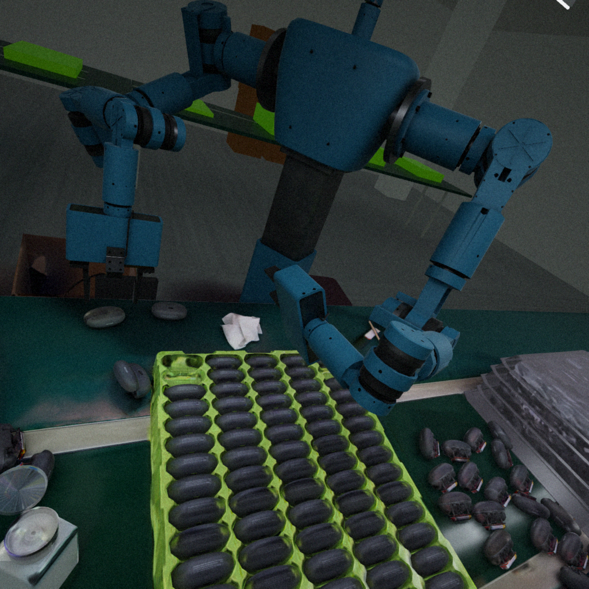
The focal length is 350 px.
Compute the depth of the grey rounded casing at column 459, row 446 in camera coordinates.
66.8 centimeters
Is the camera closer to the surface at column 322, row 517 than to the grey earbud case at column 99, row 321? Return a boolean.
true
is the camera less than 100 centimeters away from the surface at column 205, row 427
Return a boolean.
true
